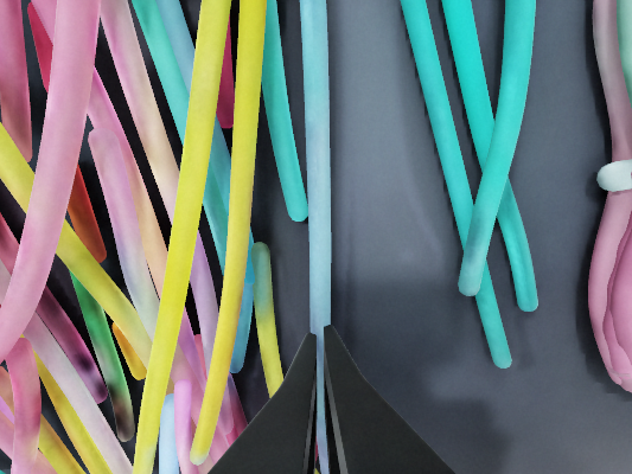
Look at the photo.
- how far apart the teal strand at (468, 40) and the yellow strand at (168, 326)
In inches, please. Round it.
- approx. 4 inches
- The spot at pixel (377, 268) to the spot at pixel (68, 46), how far? In inches, please. Round it.
- approx. 4 inches
- how far is the spot at pixel (597, 286) from the spot at pixel (371, 186) in real life
In inches, please. Round it.
- approx. 3 inches
- Can you tell if the teal strand at (468, 40) is closer to the camera than the spot at pixel (377, 268)?
- yep
